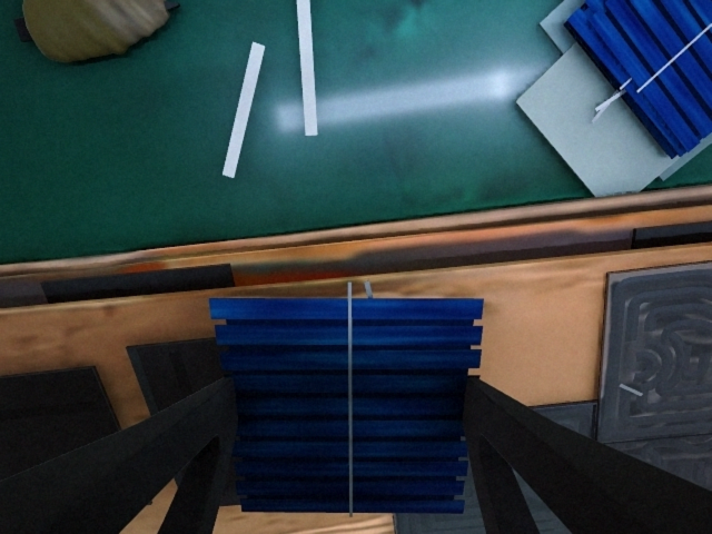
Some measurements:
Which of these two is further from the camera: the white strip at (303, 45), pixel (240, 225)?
It's pixel (240, 225).
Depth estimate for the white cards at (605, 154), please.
It's 178 millimeters away.
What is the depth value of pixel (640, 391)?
Depth: 155 millimeters.
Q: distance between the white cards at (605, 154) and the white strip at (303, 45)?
Best guess: 131 millimeters.
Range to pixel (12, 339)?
Roughly 155 millimeters.
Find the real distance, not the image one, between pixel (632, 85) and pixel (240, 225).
Roughly 167 millimeters.
